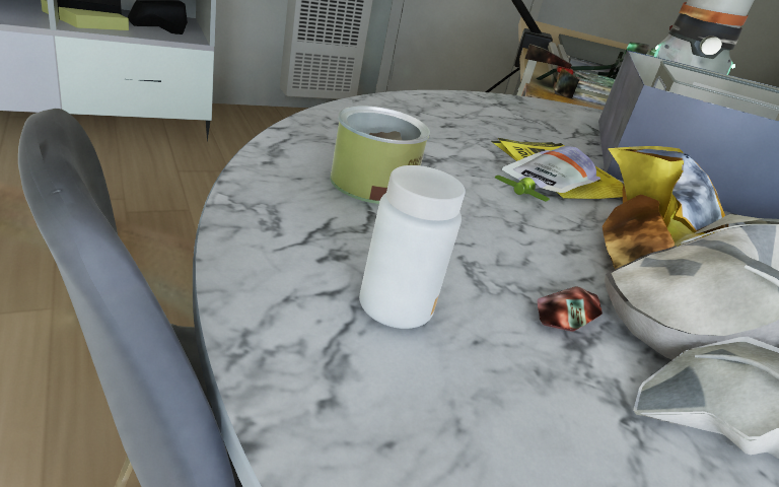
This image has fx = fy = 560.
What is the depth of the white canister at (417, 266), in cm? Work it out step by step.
Real span ≈ 5.0 cm
Edge pixels: (368, 254), (445, 274)
Span in the image = √((445 − 368)² + (274 − 254)²) = 80 px
Depth = focal length × real span / span in the image = 560 × 5.0 / 80 = 35.0 cm
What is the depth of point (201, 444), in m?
0.274
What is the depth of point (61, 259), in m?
0.291
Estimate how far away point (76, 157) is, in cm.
40.5
